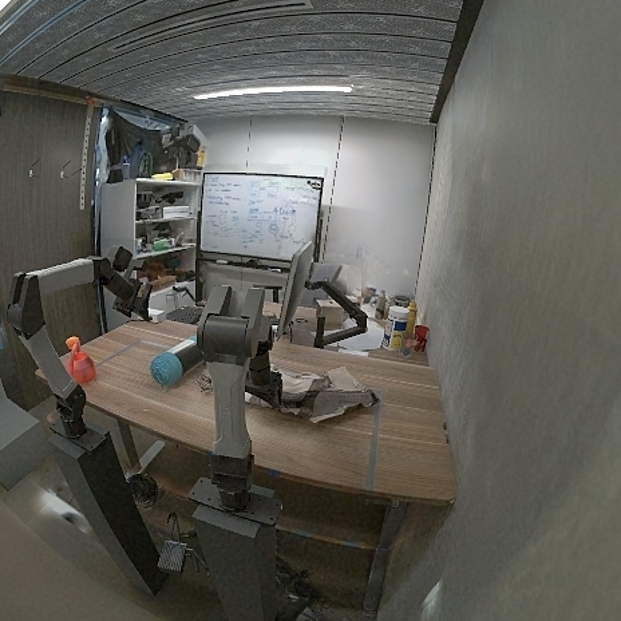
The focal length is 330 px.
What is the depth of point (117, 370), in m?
1.041
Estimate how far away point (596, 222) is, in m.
0.315
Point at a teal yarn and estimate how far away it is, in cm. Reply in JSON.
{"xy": [162, 363], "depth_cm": 97.0}
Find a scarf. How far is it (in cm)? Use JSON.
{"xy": [304, 398], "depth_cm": 91.3}
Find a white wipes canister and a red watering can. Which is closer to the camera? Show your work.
White wipes canister: pixel (392, 343), depth ≈ 162.1 cm
Red watering can: pixel (78, 370), depth ≈ 88.9 cm
Compare the depths: 88.9 < 162.1
Closer: red watering can
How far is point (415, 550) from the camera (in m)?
0.844
